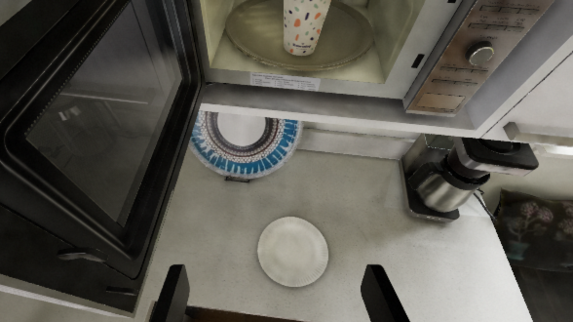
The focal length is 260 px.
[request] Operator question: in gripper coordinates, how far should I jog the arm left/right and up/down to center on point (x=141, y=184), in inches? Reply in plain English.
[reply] The sideways and vertical offset from the gripper's axis to point (x=141, y=184) is 5.8 inches to the left and 2.5 inches down.
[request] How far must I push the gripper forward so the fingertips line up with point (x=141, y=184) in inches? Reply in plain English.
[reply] The remaining forward travel before the fingers are even with point (x=141, y=184) is 6.3 inches.
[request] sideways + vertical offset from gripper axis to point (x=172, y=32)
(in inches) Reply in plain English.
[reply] For the TCP to aim directly at point (x=172, y=32), the required in-plane correction is 5.0 inches to the left and 3.4 inches up.
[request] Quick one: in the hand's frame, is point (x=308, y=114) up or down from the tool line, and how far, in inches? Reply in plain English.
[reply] In the gripper frame, the vertical correction needed to align with point (x=308, y=114) is 1.9 inches down.
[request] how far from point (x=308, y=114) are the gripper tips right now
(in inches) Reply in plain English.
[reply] Distance from the claw tips to point (x=308, y=114) is estimated at 15.1 inches.
